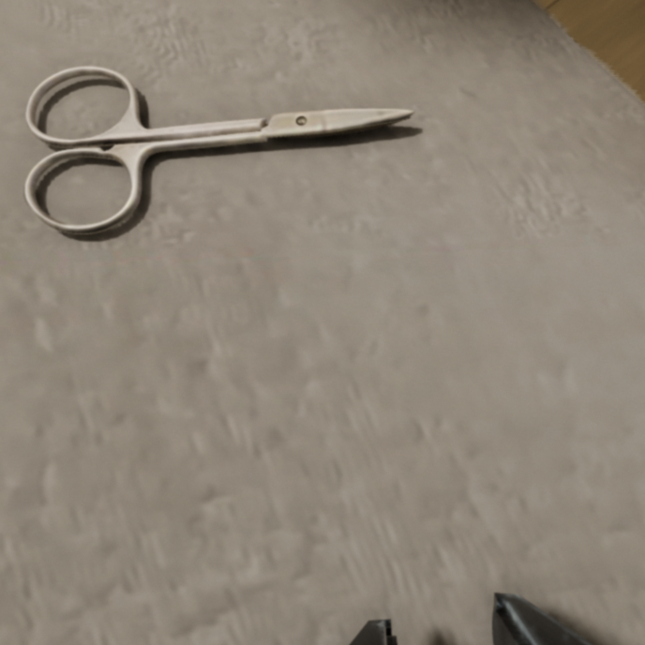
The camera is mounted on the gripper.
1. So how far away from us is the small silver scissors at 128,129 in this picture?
About 107 mm.
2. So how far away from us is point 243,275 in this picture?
About 101 mm.
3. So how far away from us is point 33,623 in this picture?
About 96 mm.
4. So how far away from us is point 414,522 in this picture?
About 91 mm.
